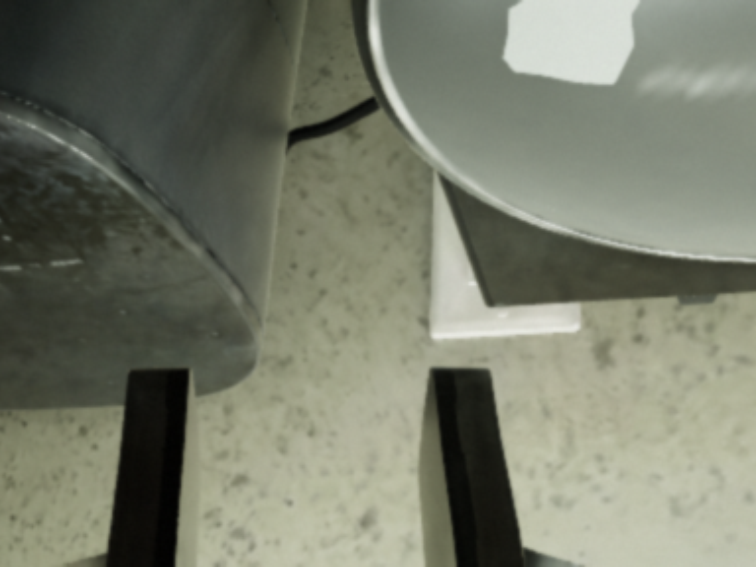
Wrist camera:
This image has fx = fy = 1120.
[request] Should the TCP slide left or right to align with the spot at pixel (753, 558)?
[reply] right
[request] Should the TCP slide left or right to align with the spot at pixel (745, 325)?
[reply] right
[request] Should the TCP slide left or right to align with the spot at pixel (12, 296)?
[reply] left
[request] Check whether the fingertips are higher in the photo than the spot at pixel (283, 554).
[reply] yep
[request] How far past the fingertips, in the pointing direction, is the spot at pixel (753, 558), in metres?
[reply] 0.168 m
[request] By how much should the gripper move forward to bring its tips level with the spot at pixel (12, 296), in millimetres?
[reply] 238 mm
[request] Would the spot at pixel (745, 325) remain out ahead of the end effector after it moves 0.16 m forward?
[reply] yep
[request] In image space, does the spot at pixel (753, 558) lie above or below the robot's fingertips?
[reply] below
